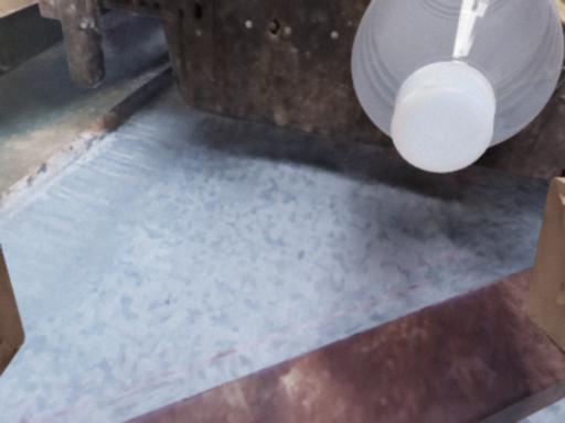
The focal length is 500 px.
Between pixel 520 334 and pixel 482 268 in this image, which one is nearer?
pixel 520 334

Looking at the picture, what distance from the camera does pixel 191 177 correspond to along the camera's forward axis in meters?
0.52

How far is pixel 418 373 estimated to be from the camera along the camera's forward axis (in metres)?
0.32

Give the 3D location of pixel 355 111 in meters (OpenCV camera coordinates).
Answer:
(0.068, -0.092, 0.461)

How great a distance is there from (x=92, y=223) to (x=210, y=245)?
115mm

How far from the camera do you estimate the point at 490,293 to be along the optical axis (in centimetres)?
36.9

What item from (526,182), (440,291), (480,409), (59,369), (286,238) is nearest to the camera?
(480,409)

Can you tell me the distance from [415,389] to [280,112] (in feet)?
0.93

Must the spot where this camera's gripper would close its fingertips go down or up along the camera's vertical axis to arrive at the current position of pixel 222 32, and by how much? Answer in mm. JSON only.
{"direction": "up", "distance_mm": 167}

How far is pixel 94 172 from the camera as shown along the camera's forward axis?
0.53m

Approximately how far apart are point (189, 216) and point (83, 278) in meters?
0.11

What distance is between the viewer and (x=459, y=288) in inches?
16.87

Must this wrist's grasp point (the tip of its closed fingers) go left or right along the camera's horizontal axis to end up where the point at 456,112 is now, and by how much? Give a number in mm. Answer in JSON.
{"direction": "right", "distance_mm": 52}

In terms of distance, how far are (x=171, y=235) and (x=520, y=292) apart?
11.63 inches

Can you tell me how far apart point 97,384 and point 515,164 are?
15.38 inches

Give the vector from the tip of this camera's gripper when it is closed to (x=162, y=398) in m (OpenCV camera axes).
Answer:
(-0.081, 0.120, 0.269)

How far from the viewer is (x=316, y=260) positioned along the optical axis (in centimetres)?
44.4

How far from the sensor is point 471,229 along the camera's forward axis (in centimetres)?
48.5

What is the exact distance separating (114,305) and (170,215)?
0.370ft

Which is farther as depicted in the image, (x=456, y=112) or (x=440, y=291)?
(x=440, y=291)

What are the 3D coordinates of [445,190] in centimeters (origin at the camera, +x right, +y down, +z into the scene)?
(17.2, -2.3, 53.0)

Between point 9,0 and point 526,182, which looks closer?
point 526,182

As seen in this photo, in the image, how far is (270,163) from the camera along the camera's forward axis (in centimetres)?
54.8

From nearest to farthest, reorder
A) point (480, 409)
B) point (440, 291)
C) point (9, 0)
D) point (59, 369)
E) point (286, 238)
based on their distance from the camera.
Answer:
1. point (480, 409)
2. point (59, 369)
3. point (440, 291)
4. point (286, 238)
5. point (9, 0)

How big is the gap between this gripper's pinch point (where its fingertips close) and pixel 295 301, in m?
0.34

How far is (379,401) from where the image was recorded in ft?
0.98

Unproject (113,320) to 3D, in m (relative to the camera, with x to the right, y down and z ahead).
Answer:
(-0.131, 0.084, 0.387)
